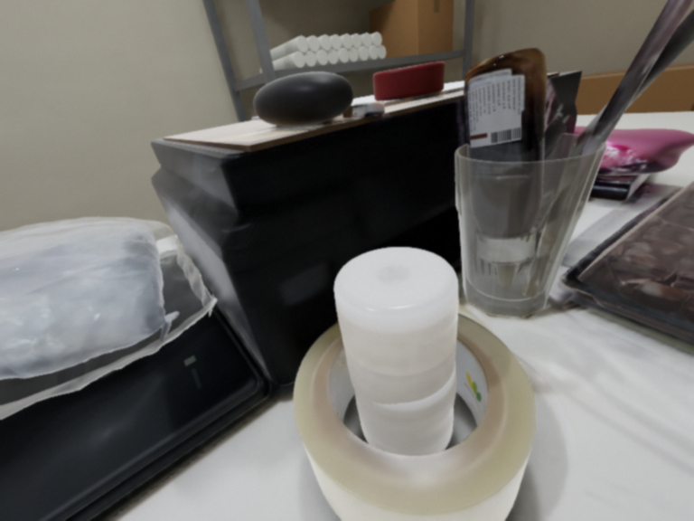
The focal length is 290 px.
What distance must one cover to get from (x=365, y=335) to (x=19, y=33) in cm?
155.8

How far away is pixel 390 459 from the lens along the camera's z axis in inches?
4.54

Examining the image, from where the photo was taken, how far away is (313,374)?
156 millimetres

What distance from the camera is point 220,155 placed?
0.153 meters

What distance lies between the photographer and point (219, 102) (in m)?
1.350

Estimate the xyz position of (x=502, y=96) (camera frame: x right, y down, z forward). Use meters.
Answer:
(0.095, -0.100, 0.178)

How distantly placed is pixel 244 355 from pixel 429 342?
0.522 ft

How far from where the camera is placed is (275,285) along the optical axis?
172mm

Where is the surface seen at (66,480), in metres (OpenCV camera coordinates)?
(-0.144, 0.113, 0.151)

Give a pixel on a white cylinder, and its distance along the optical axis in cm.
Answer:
(410,336), 10.8 cm

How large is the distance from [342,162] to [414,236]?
19.7cm

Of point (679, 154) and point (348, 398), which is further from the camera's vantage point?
point (679, 154)

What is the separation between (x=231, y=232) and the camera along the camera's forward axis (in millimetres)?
159

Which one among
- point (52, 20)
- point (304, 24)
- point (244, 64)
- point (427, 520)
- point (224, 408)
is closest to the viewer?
point (427, 520)

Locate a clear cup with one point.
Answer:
(500, 214)

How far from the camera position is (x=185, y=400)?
0.602 ft

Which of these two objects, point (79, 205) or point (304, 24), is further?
point (304, 24)

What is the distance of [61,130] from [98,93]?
0.627 ft

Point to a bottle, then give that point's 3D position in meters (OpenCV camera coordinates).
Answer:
[503, 122], at (0.098, -0.086, 0.183)

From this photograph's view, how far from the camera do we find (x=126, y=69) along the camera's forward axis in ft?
3.702
